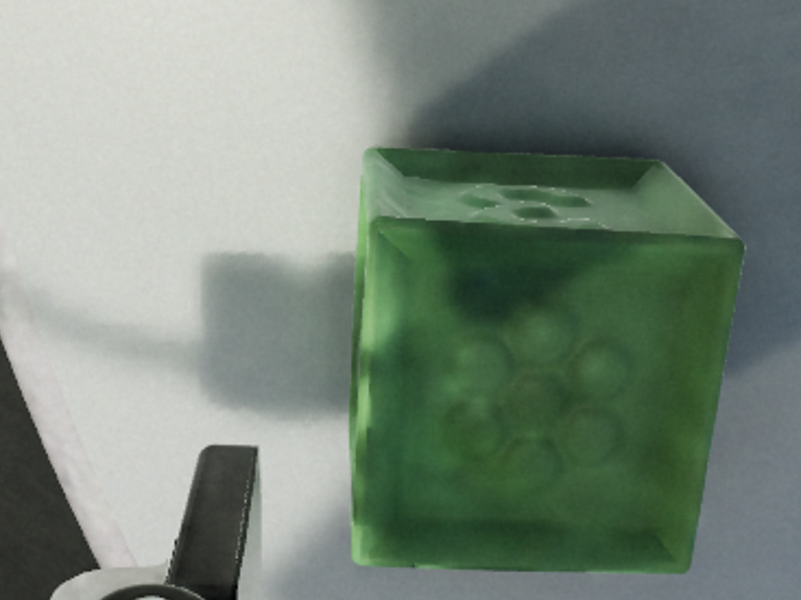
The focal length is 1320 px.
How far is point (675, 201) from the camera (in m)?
0.21
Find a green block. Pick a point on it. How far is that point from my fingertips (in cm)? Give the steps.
Where the fingertips would meet: pixel (561, 492), depth ≈ 17.4 cm
Green block: pixel (535, 348), depth ≈ 19.4 cm
Ahead = object depth − fingertip depth = 19.4 − 17.4 = 2.0 cm
Right of the fingertips ≈ -0.1 cm
Down from the fingertips ≈ -2.1 cm
Distance = √(ahead² + right² + down²) = √(2.0² + (-0.1)² + (-2.1)²) = 2.9 cm
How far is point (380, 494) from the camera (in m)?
0.20
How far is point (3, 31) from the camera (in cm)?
22.2
